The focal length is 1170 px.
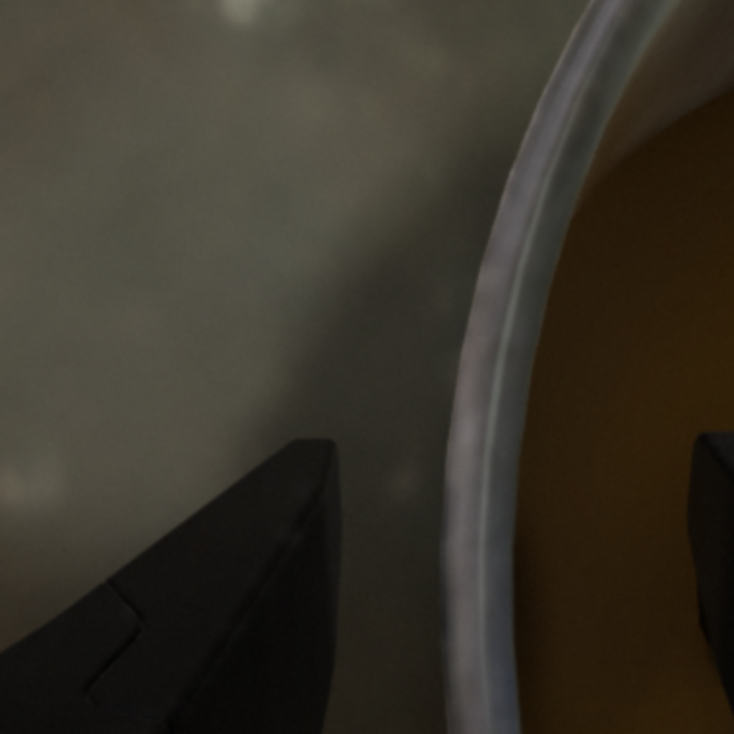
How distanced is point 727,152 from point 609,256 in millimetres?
24

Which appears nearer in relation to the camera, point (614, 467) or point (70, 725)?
point (70, 725)

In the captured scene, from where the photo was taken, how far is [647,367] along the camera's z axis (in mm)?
154

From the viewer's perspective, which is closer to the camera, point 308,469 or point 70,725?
point 70,725

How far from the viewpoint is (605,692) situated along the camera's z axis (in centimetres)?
14.8

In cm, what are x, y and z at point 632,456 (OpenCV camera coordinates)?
(3.5, 1.2, 15.2)

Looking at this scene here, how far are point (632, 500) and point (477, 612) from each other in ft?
0.238

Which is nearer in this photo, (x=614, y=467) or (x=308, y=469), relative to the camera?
(x=308, y=469)

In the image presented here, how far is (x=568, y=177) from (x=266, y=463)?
0.113 feet

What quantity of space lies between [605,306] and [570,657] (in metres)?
0.046

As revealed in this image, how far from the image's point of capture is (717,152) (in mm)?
160

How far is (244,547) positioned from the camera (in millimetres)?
82

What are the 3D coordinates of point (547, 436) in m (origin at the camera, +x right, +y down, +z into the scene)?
(0.023, 0.009, 0.149)

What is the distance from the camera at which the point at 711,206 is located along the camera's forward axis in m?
0.159

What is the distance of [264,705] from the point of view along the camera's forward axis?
7.8cm

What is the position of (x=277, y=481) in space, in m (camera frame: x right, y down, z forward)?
(-0.007, 0.009, 0.095)

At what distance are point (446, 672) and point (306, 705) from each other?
0.012m

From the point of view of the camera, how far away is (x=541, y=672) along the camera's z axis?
5.73 inches

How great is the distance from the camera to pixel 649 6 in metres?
0.093

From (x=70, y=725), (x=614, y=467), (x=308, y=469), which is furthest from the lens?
(x=614, y=467)

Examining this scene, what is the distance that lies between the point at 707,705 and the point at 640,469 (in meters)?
0.032

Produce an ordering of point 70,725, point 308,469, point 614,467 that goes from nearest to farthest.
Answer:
point 70,725 → point 308,469 → point 614,467

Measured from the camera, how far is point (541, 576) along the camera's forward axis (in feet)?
0.482
